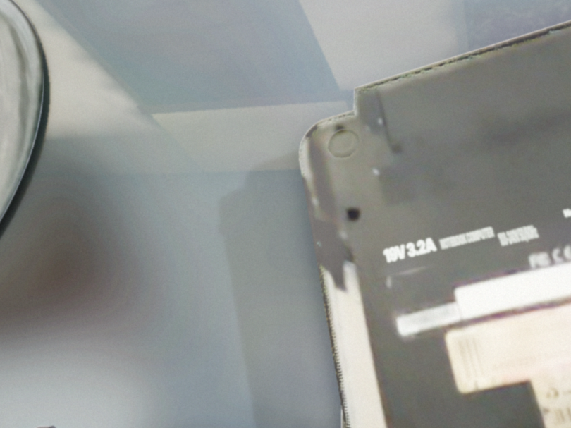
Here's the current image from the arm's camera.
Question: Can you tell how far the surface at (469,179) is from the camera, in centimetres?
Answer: 27.3 centimetres

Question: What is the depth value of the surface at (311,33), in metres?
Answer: 0.393 metres

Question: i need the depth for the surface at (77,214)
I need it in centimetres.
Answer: 39.5 centimetres

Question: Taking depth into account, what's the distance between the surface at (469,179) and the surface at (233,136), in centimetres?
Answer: 15.8 centimetres

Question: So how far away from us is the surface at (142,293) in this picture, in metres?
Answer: 0.355 metres

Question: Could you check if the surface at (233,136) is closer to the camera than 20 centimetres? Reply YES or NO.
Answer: NO

